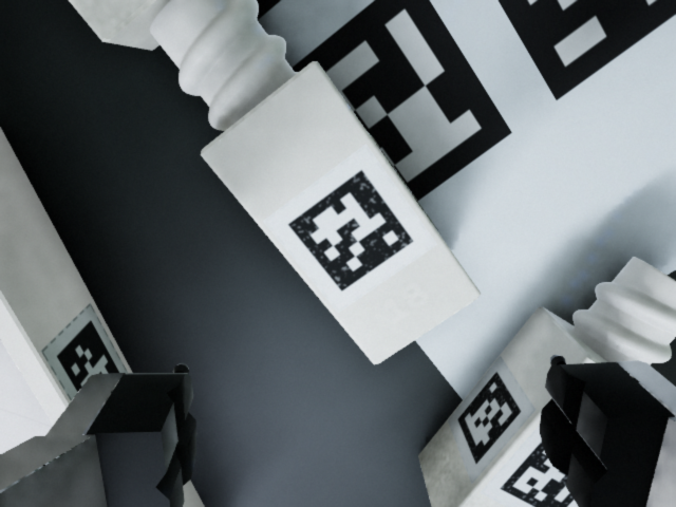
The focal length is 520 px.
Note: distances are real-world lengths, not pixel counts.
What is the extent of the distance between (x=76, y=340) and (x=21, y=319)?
0.018 meters

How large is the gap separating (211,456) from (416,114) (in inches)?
4.76

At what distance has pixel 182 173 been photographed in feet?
0.444

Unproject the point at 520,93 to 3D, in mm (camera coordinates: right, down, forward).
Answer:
(46, -41, 131)

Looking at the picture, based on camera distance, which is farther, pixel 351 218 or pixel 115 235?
pixel 115 235

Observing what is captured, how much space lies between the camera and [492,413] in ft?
0.469

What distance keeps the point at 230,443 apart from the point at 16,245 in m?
0.085

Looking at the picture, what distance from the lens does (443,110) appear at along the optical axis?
5.19 inches

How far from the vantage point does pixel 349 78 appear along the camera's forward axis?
0.129 metres

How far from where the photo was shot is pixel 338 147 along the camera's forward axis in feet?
0.344

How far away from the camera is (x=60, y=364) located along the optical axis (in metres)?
0.122

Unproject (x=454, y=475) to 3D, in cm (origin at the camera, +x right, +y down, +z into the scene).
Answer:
(3.3, 6.2, 14.4)

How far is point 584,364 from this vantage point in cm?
8.3

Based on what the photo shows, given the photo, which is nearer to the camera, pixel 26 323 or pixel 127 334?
pixel 26 323

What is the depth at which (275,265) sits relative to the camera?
0.473 ft

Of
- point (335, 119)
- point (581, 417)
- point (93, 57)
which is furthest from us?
point (93, 57)

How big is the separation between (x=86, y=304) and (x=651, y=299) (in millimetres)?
146
